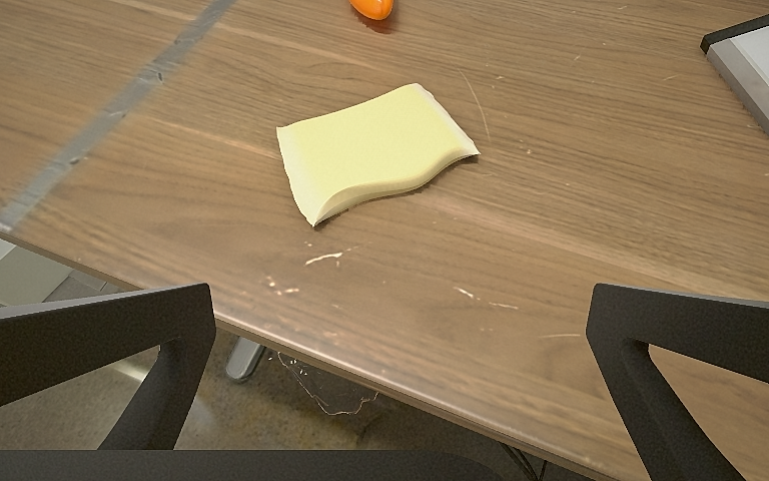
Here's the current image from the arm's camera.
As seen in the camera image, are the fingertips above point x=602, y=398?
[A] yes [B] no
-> A
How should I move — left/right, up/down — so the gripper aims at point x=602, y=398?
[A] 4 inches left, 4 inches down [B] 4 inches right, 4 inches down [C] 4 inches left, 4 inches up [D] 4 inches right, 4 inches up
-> B
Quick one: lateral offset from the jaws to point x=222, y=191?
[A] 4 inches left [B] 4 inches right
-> A
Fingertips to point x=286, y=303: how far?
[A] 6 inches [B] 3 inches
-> A
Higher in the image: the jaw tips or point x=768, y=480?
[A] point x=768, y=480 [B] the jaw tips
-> B
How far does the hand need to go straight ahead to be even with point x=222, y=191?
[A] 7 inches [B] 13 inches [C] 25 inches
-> A
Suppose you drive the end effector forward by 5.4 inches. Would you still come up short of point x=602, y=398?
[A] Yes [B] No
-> B
